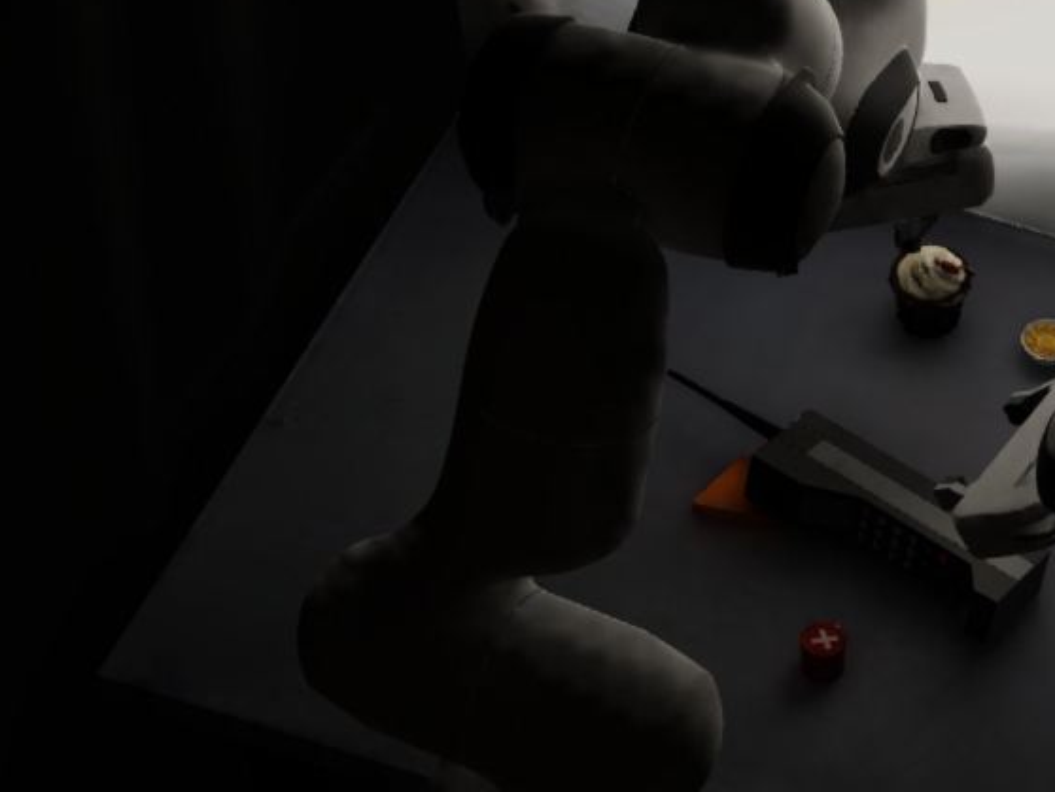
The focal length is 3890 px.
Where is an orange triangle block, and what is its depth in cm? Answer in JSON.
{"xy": [719, 505], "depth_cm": 272.1}
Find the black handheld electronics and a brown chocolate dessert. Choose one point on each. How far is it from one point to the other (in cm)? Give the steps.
Black handheld electronics: pixel (855, 484), depth ≈ 269.0 cm
Brown chocolate dessert: pixel (948, 282), depth ≈ 280.6 cm
Difference in the image plane ≈ 15.2 cm
Depth difference = 280.6 - 269.0 = 11.6 cm
Total distance = √(difference in the image plane² + depth difference²) = √(15.2² + 11.6²) = 19.1 cm
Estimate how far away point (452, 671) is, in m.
2.174
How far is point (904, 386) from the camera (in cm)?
281.7
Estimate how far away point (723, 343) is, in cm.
283.8
